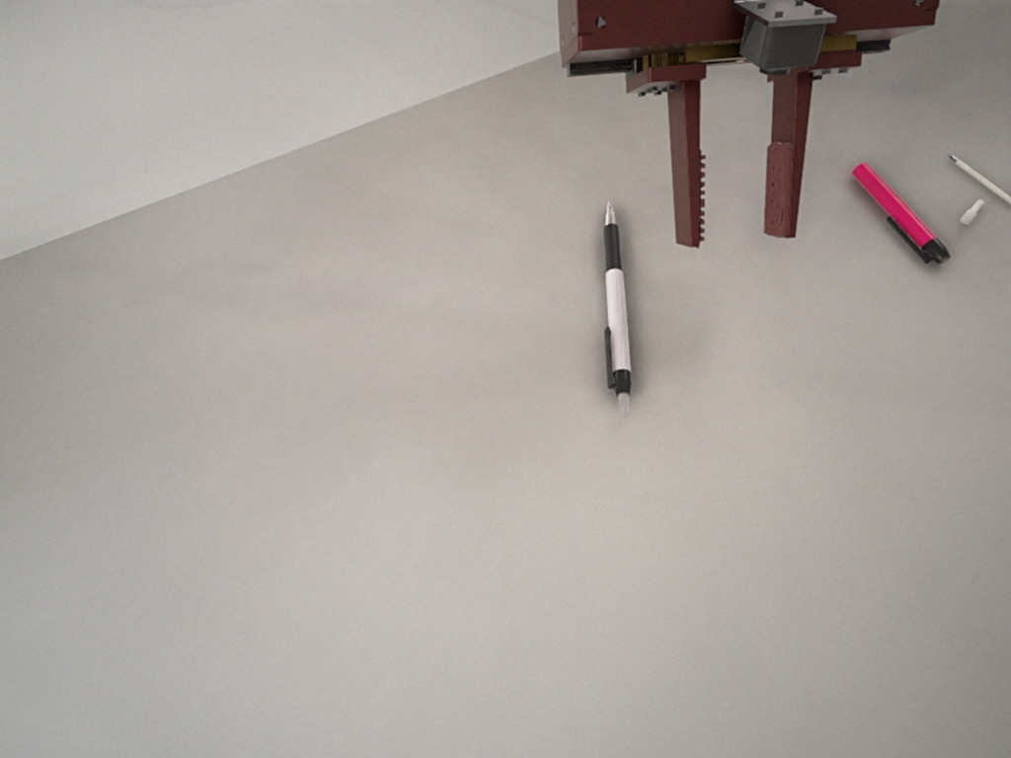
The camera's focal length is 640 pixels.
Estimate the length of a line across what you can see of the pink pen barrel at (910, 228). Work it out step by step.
Real span ~ 8.0 cm
Edges: (854, 168), (942, 262)
Span in pixels = sqrt((942 - 854)**2 + (262 - 168)**2) = 129 px
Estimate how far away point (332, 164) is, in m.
0.433
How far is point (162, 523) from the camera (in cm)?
31.3
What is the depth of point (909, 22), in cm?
27.9
